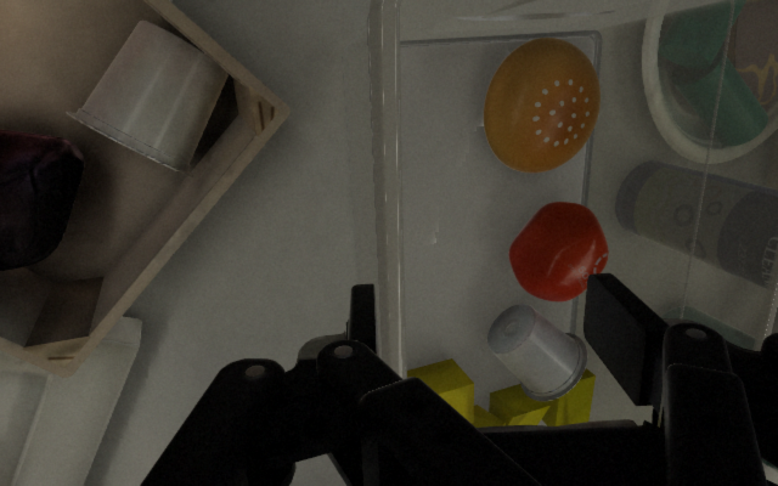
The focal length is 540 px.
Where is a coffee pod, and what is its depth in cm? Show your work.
Position in the image: (156, 89)
Edges: (127, 148), (182, 39)
Apparent size = sqrt((182 - 127)**2 + (148 - 39)**2) = 122 px
Actual size ~ 4.4 cm
Distance = focal length * actual size / apparent size = 540 * 4.4 / 122 = 19.5 cm
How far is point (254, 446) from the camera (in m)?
0.111
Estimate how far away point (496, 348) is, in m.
0.328
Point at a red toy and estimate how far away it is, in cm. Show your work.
Position in the image: (569, 232)
Edges: (525, 291), (593, 213)
Apparent size = sqrt((593 - 525)**2 + (291 - 213)**2) = 103 px
Actual size ~ 5.8 cm
Distance = focal length * actual size / apparent size = 540 * 5.8 / 103 = 30.4 cm
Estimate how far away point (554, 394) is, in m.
0.329
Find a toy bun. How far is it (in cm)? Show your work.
Position in the image: (533, 101)
Edges: (542, 37), (542, 172)
Apparent size = 172 - 37 = 135 px
Actual size ~ 7.0 cm
Distance = focal length * actual size / apparent size = 540 * 7.0 / 135 = 28.0 cm
